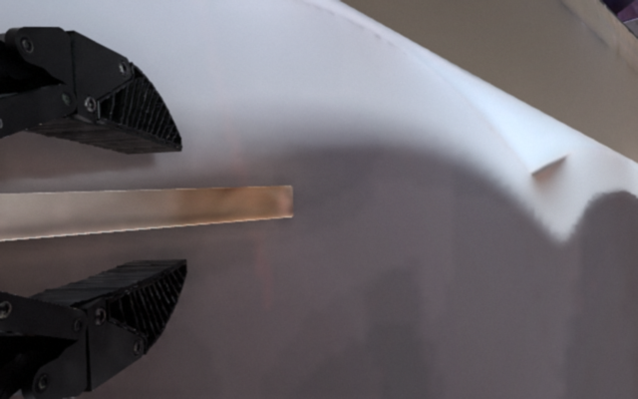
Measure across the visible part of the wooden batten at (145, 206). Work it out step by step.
Actual span ≈ 1.7 cm
Endpoints: (145, 189), (146, 228)
Span in the image = √((146 - 145)² + (228 - 189)²) = 39 px
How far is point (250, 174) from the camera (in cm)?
23.7
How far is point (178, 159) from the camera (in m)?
0.212
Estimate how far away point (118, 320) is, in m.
0.133
